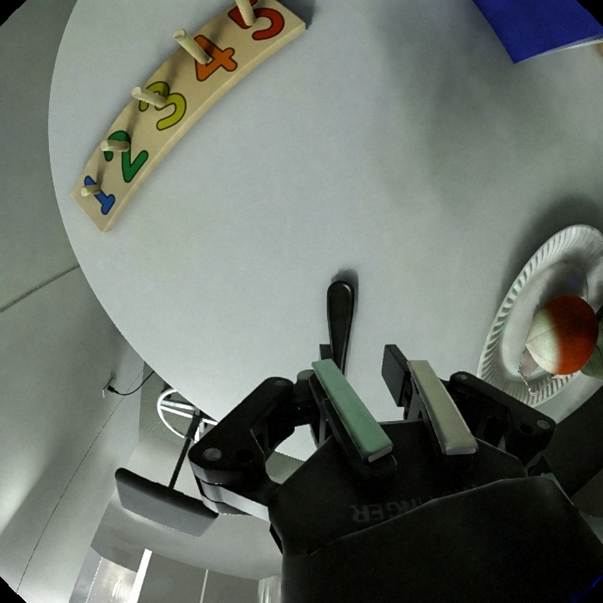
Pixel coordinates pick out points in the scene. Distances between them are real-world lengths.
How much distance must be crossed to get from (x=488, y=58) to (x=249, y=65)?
18.2cm

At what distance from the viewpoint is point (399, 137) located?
0.160 m

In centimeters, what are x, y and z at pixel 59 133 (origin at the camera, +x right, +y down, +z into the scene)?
(-21.1, -14.7, 14.8)

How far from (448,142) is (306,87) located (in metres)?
0.106

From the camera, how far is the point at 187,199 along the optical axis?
18.0cm

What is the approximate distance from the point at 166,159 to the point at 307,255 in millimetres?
126

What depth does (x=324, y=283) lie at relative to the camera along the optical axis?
0.675 ft

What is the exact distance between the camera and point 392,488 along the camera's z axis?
0.063m

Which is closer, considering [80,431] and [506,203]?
[506,203]

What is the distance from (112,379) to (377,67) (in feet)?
4.852

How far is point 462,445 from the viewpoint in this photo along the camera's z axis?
0.216 ft

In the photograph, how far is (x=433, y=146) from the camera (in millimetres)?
161

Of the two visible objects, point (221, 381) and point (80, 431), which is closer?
point (221, 381)

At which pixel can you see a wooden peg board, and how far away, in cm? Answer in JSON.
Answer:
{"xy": [174, 84], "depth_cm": 13.3}

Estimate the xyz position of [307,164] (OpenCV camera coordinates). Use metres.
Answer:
(0.004, -0.090, 0.170)

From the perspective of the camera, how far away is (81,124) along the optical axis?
14.8 centimetres

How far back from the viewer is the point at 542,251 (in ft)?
0.555

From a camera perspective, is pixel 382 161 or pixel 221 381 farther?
pixel 221 381

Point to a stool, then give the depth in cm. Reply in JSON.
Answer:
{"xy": [174, 513], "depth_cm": 84.4}
